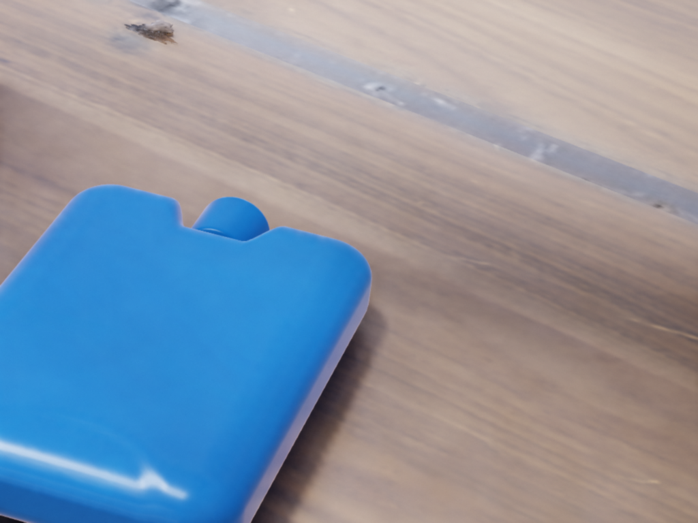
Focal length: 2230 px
What is the depth value of the spot at [450, 178], in centimetres?
69.8 centimetres
What is the depth value of the spot at [135, 7], in centimetres?
77.4 centimetres
What is the depth value of the spot at [414, 50], in centimetres?
76.9 centimetres
What is the depth value of the spot at [570, 126], in centimetres?
73.4 centimetres
What is the depth value of the spot at [552, 178], in centimetres?
70.4 centimetres
What is the depth value of the spot at [625, 287], in centimetres?
65.5 centimetres
Guess how far the spot at [136, 181] is from the lens. I need it in centimetres.
67.7 centimetres
